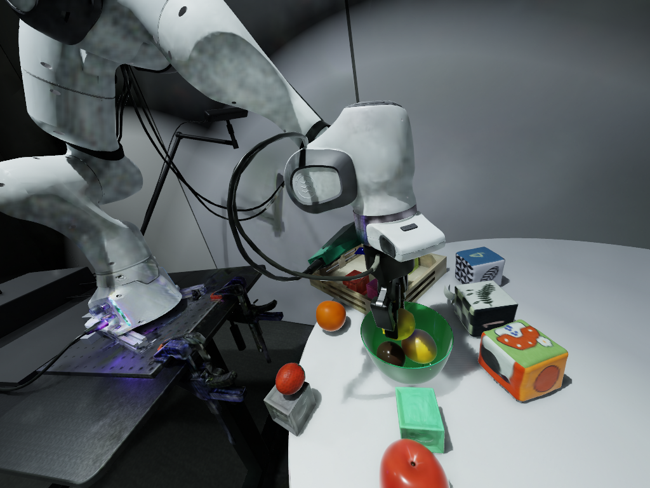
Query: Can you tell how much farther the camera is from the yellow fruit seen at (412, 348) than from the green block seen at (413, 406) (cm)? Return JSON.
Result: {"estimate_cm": 8.7}
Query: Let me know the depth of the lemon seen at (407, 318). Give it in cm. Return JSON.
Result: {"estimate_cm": 39.4}
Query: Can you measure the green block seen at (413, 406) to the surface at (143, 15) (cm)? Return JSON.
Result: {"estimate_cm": 61.2}
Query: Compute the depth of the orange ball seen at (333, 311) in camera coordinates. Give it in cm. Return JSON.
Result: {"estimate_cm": 51.2}
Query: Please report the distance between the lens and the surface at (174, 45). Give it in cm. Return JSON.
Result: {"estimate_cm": 28.3}
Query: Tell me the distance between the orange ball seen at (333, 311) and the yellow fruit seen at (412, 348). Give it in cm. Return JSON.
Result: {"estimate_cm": 17.7}
